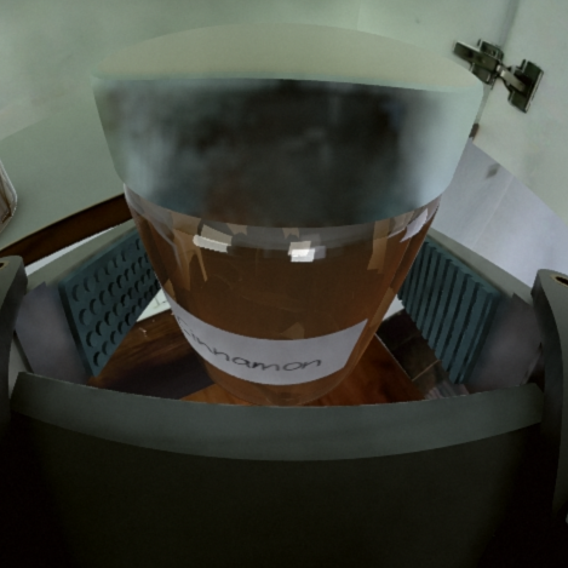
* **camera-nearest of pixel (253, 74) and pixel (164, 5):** Pixel (253, 74)
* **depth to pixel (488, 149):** 30.1 centimeters
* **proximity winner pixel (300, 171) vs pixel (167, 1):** Pixel (300, 171)
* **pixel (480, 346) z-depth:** 5.0 centimeters
